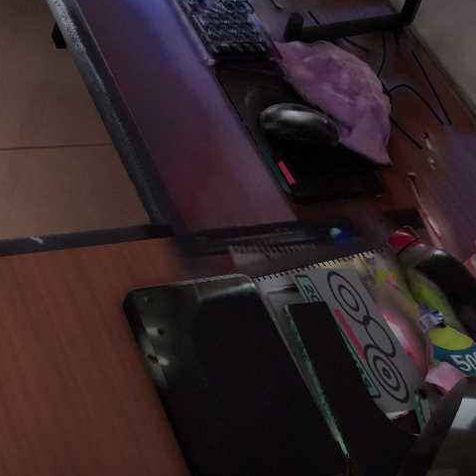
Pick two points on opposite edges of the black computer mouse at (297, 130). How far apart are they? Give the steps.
Real size ≈ 5.7 cm
Edge pixels: (296, 147), (299, 105)
Apparent size = √((299 - 296)² + (147 - 105)²) = 42 px
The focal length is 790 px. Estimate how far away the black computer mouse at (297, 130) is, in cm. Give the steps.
Depth = focal length · real size / apparent size = 790 · 5.7 / 42 = 107.2 cm
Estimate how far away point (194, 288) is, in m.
0.837
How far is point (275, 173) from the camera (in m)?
1.027
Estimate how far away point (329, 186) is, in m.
1.053
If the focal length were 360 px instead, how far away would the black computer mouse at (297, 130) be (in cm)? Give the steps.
Depth = focal length · real size / apparent size = 360 · 5.7 / 42 = 48.9 cm
